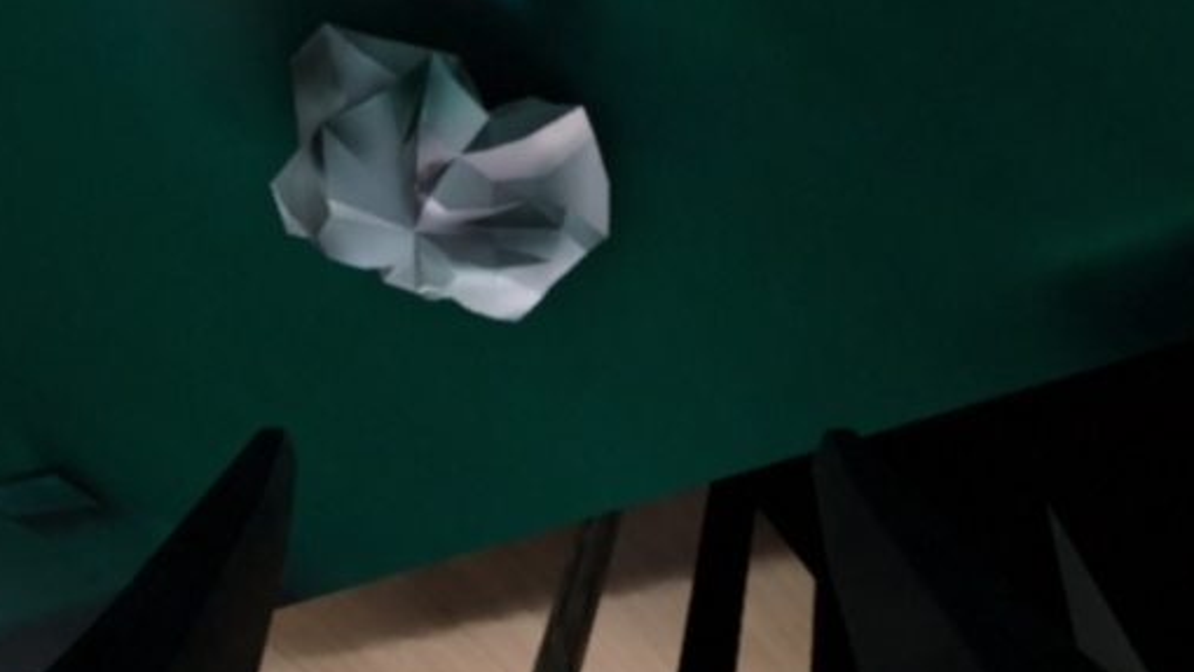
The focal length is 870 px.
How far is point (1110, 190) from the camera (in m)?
0.195
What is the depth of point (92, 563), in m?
0.457
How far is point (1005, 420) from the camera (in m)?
0.919
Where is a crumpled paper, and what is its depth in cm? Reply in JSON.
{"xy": [532, 209], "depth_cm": 20.4}
